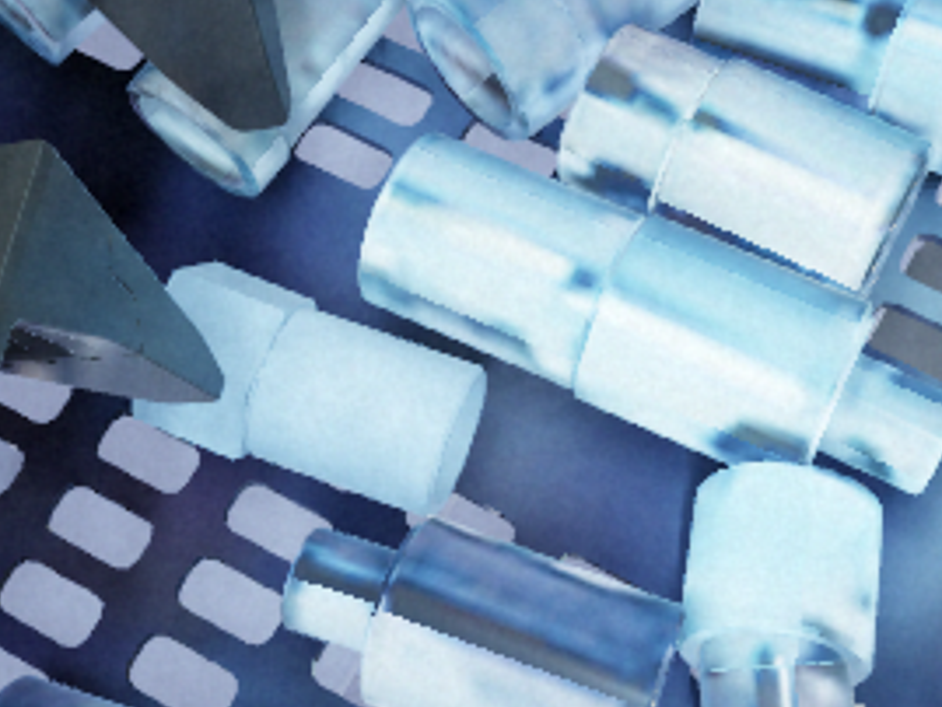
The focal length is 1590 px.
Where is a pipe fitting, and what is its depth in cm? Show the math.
Location: (761, 397)
Edges: (623, 418), (700, 231)
Size in pixels = sqrt((700 - 623)**2 + (418 - 231)**2) = 202 px
Actual size ~ 3.4 cm
Depth = focal length * actual size / size in pixels = 1590 * 3.4 / 202 = 26.8 cm
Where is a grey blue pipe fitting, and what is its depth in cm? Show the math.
Location: (257, 330)
Edges: (279, 465), (337, 318)
Size in pixels = sqrt((337 - 279)**2 + (465 - 318)**2) = 158 px
Actual size ~ 2.7 cm
Depth = focal length * actual size / size in pixels = 1590 * 2.7 / 158 = 27.2 cm
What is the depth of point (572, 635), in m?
0.24
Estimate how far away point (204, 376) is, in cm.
22.6
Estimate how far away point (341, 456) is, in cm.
26.7
